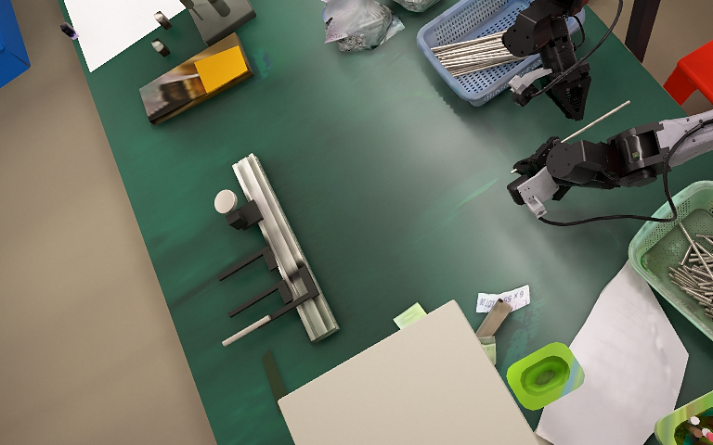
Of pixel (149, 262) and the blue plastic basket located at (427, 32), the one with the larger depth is pixel (149, 262).
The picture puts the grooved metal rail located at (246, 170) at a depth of 56 inches.
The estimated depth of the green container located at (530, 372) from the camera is 34 inches.
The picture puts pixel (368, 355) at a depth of 27 inches.
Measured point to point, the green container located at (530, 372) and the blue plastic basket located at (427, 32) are 31 inches apart.
